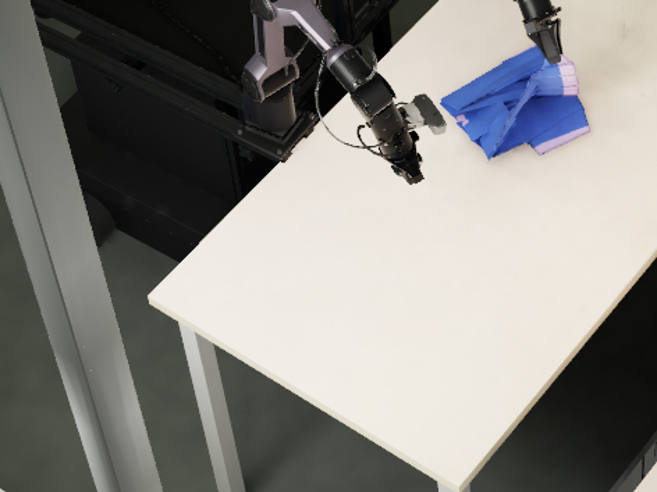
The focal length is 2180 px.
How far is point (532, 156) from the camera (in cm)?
409.7
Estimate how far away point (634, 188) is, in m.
4.02
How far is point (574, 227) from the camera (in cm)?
397.5
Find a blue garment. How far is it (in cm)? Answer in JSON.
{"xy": [497, 111], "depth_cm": 412.5}
